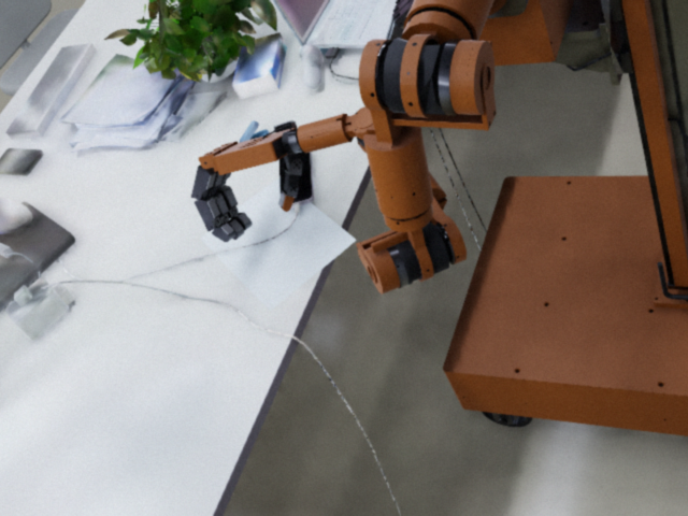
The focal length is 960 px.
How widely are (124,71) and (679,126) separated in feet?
4.685

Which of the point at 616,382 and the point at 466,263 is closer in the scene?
the point at 616,382

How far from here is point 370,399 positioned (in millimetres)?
2505

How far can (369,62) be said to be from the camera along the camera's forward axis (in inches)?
48.79

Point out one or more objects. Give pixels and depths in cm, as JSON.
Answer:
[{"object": "paper sheets", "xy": [176, 94], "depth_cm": 232.9}, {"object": "white paper sheet", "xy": [318, 245], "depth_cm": 183.5}, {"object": "green potted plant", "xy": [215, 39], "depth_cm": 214.1}]

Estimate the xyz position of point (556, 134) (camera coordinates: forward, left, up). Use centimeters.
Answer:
(289.5, -63.6, 36.9)

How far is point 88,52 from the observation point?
2.646m

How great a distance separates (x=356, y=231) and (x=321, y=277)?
1154 millimetres

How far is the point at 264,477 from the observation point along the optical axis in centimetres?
246.3

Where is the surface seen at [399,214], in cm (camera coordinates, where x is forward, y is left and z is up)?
(139.0, -8.0, 6.3)

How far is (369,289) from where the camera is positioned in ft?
9.052

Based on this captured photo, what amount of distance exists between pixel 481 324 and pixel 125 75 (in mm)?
1104

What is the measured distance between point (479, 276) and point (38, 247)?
0.999 metres

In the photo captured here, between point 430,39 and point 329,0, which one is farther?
point 329,0

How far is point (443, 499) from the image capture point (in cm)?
224.4

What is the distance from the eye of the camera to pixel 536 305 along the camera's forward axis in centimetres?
210.5

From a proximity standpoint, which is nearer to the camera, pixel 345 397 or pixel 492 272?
pixel 492 272

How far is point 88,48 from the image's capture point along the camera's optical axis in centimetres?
264.6
